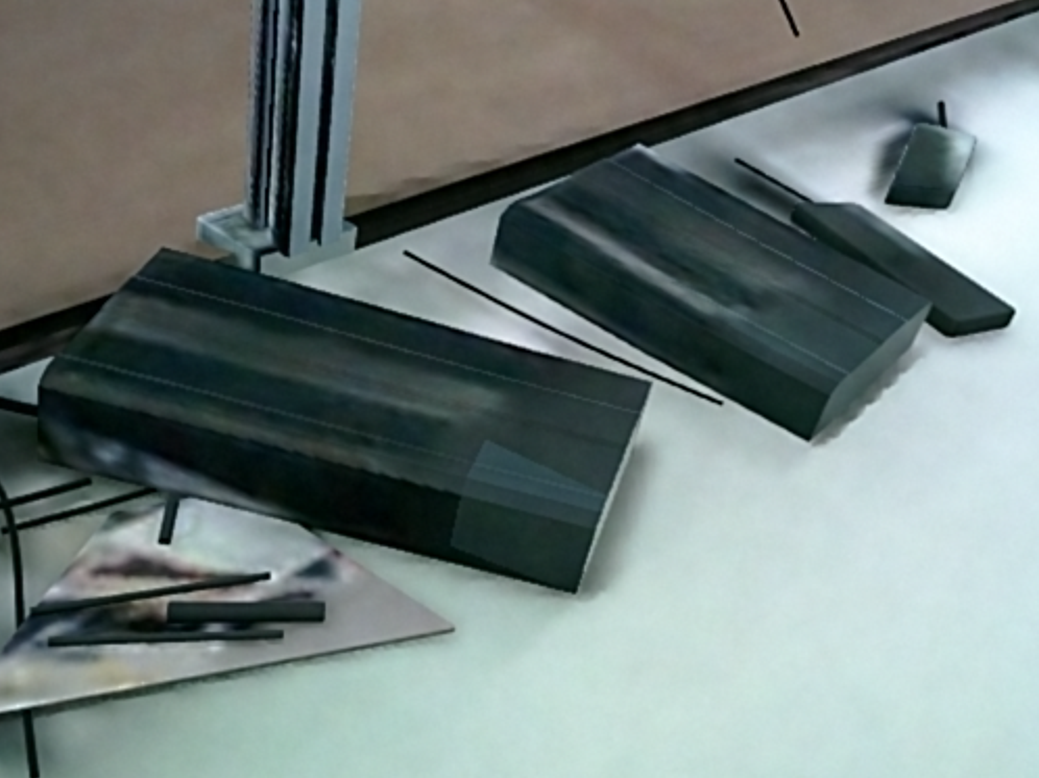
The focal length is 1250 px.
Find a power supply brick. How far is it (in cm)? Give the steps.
Position in the image: (359, 466)
Edge pixels: (67, 345), (619, 482)
Apparent span = sqrt((619 - 67)**2 + (482 - 345)**2) = 569 px
True span ~ 26.2 cm
Depth = focal length * true span / apparent span = 1250 * 26.2 / 569 = 57.6 cm
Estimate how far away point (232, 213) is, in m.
0.74
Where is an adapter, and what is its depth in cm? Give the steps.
Position in the image: (919, 182)
Edge pixels: (901, 158), (959, 181)
Apparent span = sqrt((959 - 901)**2 + (181 - 158)**2) = 62 px
True span ~ 5.1 cm
Depth = focal length * true span / apparent span = 1250 * 5.1 / 62 = 102.8 cm
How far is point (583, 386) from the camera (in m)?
0.65
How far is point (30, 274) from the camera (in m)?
0.68
